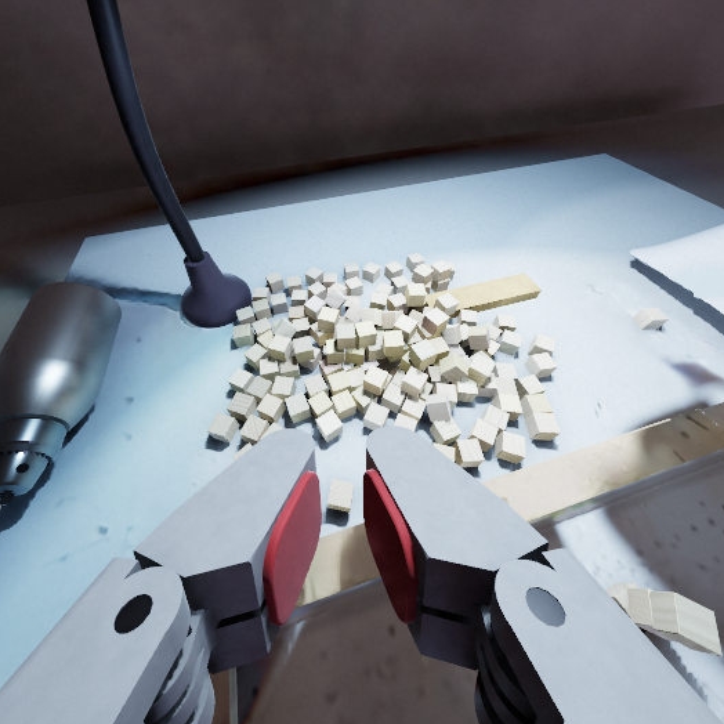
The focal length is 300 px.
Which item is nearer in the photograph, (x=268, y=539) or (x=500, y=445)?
(x=268, y=539)

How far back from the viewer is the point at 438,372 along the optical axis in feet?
0.56

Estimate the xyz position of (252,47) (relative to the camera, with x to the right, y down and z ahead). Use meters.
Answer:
(-0.156, -0.440, 0.355)

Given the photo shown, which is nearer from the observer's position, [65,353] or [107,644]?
[107,644]

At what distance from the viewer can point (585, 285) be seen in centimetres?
22.8

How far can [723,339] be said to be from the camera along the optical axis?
20.5 cm

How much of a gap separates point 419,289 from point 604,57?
2.450 ft

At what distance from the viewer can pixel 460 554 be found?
71 mm

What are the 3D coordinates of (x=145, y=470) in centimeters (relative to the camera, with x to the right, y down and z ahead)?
(-10.8, 5.1, 14.5)

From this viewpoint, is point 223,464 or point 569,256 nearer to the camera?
point 223,464

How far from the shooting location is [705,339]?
0.20m

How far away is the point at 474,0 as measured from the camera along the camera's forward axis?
1.298ft

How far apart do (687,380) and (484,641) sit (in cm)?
20.1

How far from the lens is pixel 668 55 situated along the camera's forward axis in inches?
22.12

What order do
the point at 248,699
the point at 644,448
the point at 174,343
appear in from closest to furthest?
the point at 248,699 → the point at 644,448 → the point at 174,343

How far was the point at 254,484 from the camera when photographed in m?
0.09

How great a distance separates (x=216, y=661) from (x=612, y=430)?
0.19 metres

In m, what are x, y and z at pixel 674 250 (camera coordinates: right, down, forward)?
(0.210, -0.080, 0.215)

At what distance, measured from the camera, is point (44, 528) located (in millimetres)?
130

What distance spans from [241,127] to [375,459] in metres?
0.56

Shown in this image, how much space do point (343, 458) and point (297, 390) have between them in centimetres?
4.5

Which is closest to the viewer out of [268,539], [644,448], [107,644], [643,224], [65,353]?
[107,644]

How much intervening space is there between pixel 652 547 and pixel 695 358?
12.3 cm
